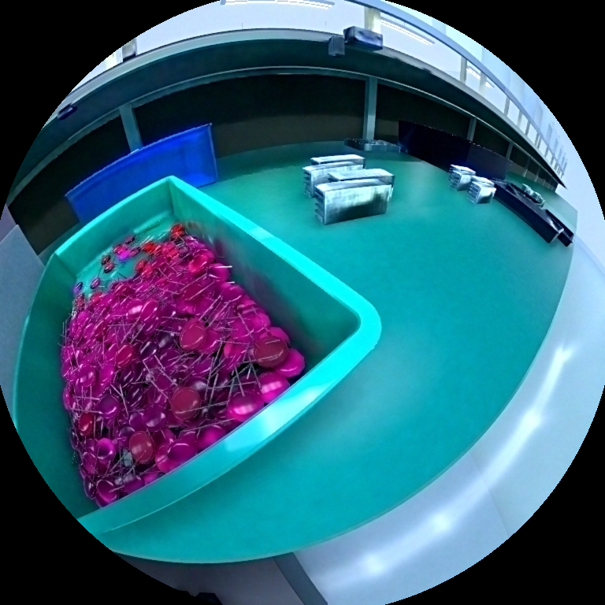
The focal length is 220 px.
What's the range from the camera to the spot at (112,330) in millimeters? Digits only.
133
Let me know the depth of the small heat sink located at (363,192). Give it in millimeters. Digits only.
216
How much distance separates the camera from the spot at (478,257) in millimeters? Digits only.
198
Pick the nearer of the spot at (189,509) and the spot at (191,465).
spot at (191,465)
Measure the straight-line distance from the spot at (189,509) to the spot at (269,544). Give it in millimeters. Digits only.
49
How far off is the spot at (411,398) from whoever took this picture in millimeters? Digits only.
113
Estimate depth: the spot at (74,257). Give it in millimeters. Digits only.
191
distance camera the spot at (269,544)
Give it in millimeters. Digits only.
61
